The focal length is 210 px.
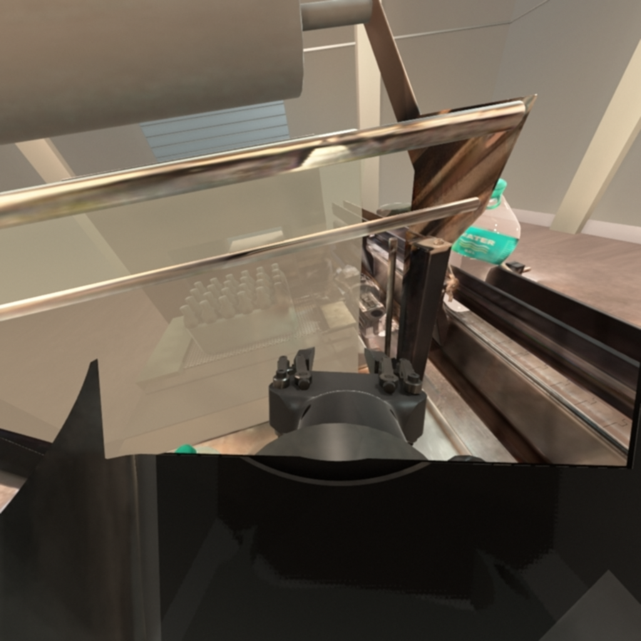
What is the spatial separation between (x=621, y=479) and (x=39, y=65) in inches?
24.19

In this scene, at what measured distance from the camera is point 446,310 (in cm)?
62.1

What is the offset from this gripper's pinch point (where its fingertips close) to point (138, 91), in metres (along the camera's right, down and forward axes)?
(-0.315, -0.403, 0.099)

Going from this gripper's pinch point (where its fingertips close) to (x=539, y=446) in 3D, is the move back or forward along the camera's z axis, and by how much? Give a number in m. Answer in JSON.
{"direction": "forward", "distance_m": 0.195}

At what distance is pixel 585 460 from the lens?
14.12 inches

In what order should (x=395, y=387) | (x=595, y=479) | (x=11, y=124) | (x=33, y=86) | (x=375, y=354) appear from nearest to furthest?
(x=595, y=479)
(x=395, y=387)
(x=375, y=354)
(x=33, y=86)
(x=11, y=124)

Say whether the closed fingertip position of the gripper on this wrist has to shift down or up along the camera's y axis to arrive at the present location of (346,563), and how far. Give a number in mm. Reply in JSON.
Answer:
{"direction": "up", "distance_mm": 17}

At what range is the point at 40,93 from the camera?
313 millimetres

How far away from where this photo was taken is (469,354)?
561 mm

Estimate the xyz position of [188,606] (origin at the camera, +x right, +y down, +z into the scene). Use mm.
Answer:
(-10, 21, 15)

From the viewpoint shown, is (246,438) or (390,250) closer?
(390,250)

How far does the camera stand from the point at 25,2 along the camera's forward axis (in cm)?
26.0

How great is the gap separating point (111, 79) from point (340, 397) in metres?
0.56

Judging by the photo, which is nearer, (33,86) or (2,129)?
(33,86)

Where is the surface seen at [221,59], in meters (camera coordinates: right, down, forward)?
(-0.155, -0.411, 0.331)

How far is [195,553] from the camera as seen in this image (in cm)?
1.5

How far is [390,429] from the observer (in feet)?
0.25

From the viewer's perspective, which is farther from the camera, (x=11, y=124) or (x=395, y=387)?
(x=11, y=124)

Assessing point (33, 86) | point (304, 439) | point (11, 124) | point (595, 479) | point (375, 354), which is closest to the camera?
point (595, 479)

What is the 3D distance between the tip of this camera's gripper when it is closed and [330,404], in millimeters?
152

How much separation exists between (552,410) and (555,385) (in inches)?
1.91

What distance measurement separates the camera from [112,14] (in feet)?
0.91

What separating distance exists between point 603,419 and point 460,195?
1.427ft

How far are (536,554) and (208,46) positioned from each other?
55.5 centimetres

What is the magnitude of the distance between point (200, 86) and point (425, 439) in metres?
0.81

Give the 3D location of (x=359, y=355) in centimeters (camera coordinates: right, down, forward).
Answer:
(13.3, 11.8, 71.3)

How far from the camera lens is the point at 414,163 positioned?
378 millimetres
